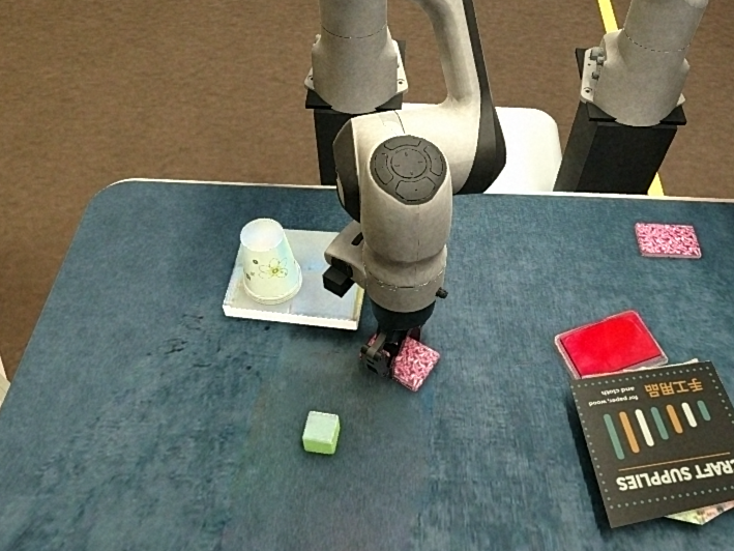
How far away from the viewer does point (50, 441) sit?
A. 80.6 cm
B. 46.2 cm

A

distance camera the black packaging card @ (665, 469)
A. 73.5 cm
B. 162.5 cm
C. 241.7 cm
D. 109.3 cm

A

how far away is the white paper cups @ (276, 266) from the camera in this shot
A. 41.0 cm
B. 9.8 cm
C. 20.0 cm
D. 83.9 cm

D

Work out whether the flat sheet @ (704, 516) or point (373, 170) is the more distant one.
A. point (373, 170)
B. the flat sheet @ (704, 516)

B

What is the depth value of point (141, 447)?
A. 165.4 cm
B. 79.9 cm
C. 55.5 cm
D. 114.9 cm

B

